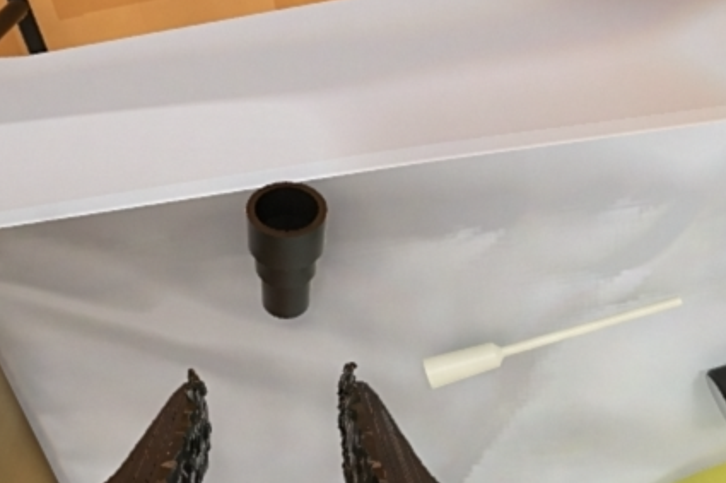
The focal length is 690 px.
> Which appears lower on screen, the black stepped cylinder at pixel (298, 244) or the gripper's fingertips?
In the picture, the gripper's fingertips appear lower than the black stepped cylinder at pixel (298, 244).
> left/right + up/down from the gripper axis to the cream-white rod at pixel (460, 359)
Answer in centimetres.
The gripper should go 4.8 cm right and 2.5 cm down.
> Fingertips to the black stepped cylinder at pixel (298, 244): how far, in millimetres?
About 31 mm.
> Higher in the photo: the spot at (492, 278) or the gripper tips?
The spot at (492, 278) is higher in the photo.
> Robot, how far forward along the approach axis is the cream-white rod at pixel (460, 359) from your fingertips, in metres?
0.037 m ahead.
